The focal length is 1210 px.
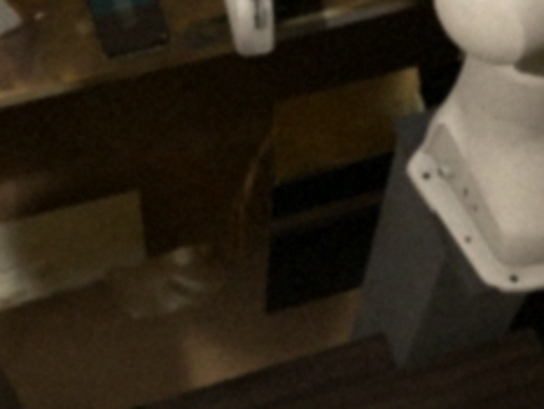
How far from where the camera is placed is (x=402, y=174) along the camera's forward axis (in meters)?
1.312

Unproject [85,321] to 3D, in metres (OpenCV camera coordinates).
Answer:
(-0.291, 0.181, 1.903)

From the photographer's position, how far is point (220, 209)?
1.995 metres

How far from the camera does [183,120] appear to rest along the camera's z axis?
2.068 meters

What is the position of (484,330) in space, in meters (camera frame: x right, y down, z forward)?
(0.268, 0.158, 1.525)

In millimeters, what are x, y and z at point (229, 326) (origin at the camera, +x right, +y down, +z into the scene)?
(-65, 189, 1906)

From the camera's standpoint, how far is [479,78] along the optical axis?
41.33 inches

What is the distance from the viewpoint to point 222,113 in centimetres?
207.6

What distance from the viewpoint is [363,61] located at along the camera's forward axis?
213.1 centimetres

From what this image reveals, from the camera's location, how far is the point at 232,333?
1.901 meters

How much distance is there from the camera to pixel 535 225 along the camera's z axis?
3.632ft

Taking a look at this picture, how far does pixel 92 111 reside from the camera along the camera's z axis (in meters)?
2.071
